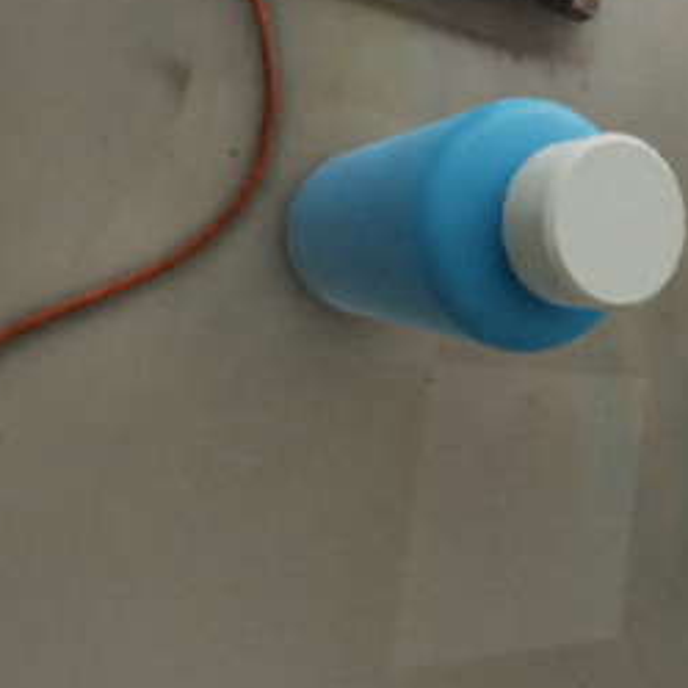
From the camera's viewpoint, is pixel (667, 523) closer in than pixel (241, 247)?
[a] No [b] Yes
[a]
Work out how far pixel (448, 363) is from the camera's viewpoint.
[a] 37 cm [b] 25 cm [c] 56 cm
[c]
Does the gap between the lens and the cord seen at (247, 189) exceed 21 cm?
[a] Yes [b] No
[a]
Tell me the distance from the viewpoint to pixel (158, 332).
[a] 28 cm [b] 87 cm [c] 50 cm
[c]
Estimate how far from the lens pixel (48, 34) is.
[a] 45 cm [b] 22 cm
[a]
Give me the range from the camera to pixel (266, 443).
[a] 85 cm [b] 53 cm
[b]
